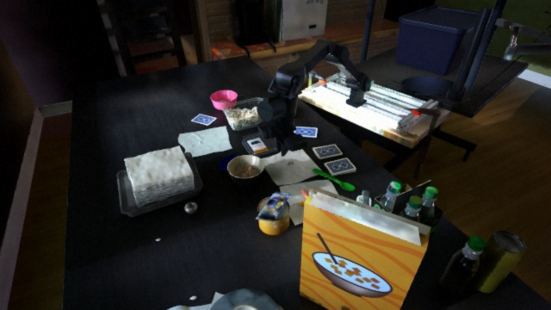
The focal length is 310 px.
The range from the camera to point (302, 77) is 84.4cm.
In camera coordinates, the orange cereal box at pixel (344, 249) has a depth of 52.7cm.
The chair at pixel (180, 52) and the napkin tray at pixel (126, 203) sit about 155.9cm from each other.
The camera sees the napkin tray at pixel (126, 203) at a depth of 88.2cm.
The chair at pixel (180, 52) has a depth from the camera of 216.1cm.
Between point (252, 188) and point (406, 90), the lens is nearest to point (252, 188).
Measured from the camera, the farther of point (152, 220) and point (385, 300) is point (152, 220).
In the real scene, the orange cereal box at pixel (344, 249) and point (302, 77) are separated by 49.2cm, point to point.
